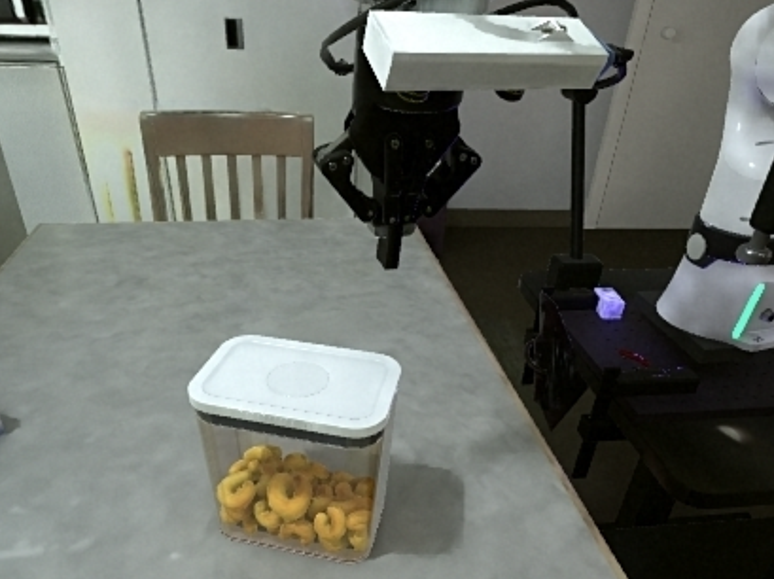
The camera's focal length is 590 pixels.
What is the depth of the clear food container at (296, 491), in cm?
50.6
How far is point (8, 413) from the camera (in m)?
0.682
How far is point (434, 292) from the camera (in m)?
0.984
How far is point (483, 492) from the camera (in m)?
0.606
